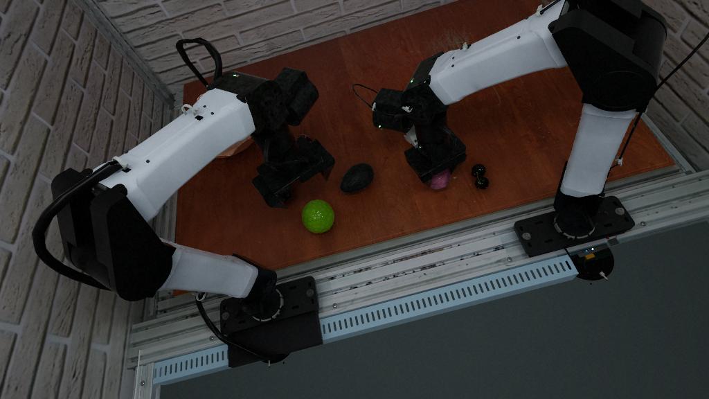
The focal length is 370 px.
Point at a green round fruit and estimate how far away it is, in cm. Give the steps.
Pixel: (320, 219)
Opposite edges: (301, 216), (334, 216)
Size in the image = 334 − 301 = 33 px
Real size ≈ 6.9 cm
Depth = focal length × real size / size in the image = 370 × 6.9 / 33 = 77.4 cm
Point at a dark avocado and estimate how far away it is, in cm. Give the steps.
Pixel: (363, 174)
Opposite edges: (343, 192), (370, 165)
Size in the image = √((370 − 343)² + (192 − 165)²) = 38 px
Real size ≈ 8.7 cm
Depth = focal length × real size / size in the image = 370 × 8.7 / 38 = 84.7 cm
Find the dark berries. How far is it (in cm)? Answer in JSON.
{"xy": [478, 169], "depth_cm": 79.0}
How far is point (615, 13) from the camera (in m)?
0.401
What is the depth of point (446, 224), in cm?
77.6
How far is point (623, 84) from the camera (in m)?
0.379
